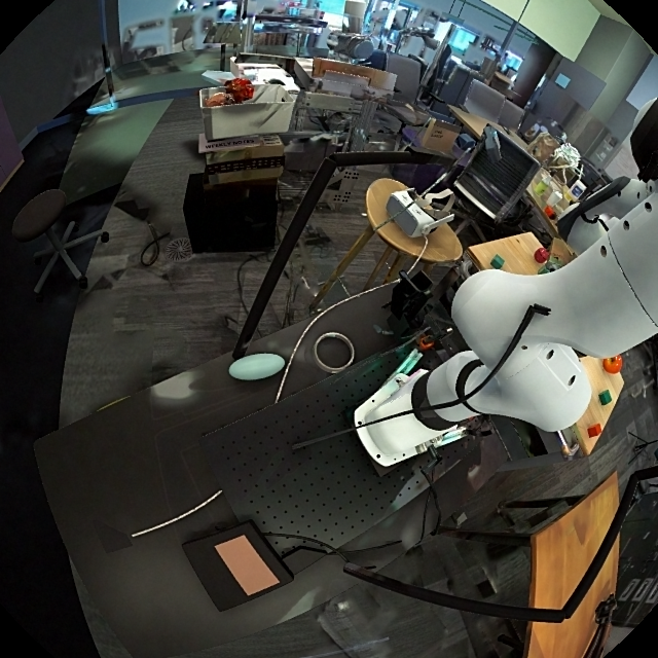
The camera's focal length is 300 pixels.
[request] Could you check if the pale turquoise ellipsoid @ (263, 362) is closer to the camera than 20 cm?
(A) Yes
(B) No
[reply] B
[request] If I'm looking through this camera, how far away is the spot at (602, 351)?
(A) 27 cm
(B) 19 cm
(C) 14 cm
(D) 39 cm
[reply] B
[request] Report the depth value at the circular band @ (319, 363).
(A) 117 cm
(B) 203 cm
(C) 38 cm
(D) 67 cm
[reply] D
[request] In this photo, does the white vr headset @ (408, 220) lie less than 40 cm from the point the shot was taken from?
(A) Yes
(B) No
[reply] B
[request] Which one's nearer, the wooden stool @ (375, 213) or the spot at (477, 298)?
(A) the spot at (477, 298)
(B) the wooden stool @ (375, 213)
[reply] A
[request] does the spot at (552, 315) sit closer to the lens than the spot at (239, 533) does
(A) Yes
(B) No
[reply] A
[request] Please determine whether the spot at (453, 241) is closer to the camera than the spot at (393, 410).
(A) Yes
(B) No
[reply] B
